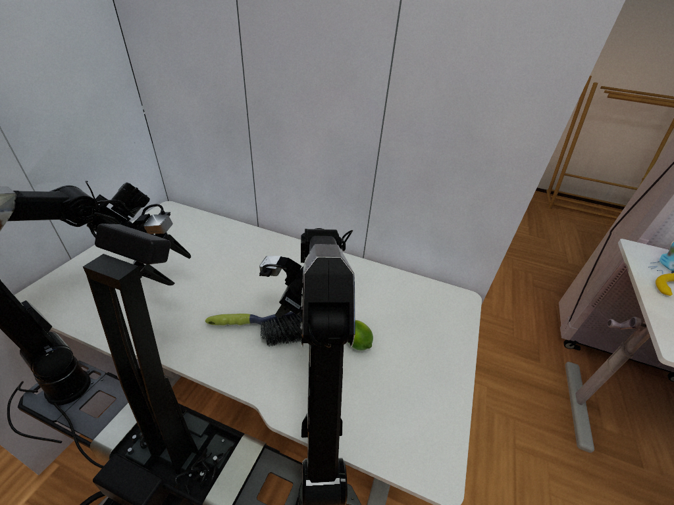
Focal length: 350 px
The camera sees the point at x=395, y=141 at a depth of 89.9cm.
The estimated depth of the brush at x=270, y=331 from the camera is 88.1cm.
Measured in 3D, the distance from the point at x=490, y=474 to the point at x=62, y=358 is 142.0cm.
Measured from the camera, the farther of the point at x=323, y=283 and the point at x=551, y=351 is the point at x=551, y=351.
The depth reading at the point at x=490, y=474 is 130.2cm.
